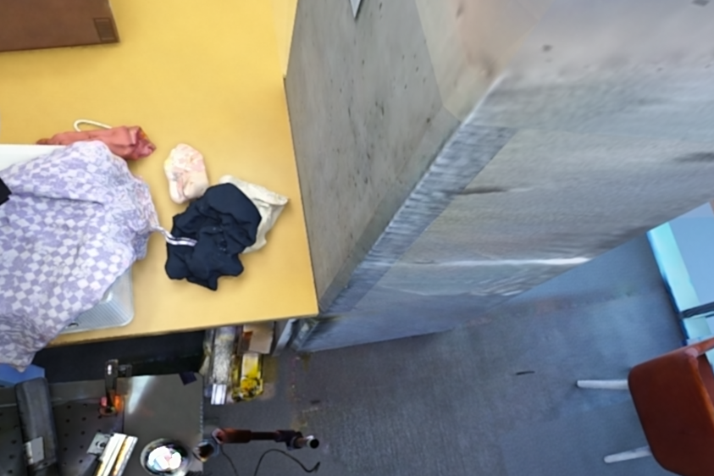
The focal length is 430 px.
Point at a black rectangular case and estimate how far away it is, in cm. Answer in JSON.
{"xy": [40, 418], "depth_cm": 78.0}
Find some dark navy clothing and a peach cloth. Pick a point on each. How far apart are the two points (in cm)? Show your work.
Dark navy clothing: pixel (234, 218), depth: about 105.3 cm
Peach cloth: pixel (185, 172), depth: about 110.3 cm
Offset across the image: about 19.1 cm
Depth offset = 110.3 - 105.3 = 5.0 cm
Straight-line distance = sqrt(offset across the image^2 + depth offset^2) = sqrt(19.1^2 + 5.0^2) = 19.7 cm
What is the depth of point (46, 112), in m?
1.08
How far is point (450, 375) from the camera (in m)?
2.06
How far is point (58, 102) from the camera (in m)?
1.10
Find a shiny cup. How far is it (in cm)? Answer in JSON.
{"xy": [163, 451], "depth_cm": 81.5}
